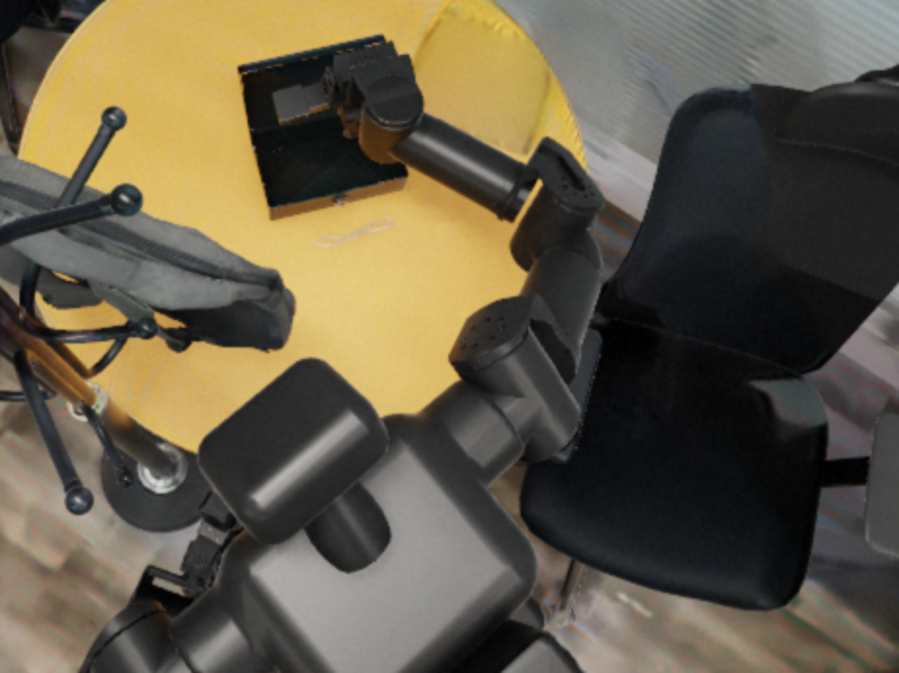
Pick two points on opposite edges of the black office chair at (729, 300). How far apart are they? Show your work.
True size ≈ 92.7 cm
Opposite edges: (708, 602), (745, 84)
Size in pixels = √((745 − 708)² + (602 − 84)²) = 519 px
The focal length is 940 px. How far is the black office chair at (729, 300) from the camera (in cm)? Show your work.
Depth = focal length × true size ÷ size in pixels = 940 × 92.7 ÷ 519 = 167.9 cm
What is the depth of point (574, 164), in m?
1.190
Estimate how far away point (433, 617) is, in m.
0.843
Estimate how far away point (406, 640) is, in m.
0.837
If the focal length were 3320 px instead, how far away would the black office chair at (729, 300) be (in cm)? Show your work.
Depth = focal length × true size ÷ size in pixels = 3320 × 92.7 ÷ 519 = 593.0 cm
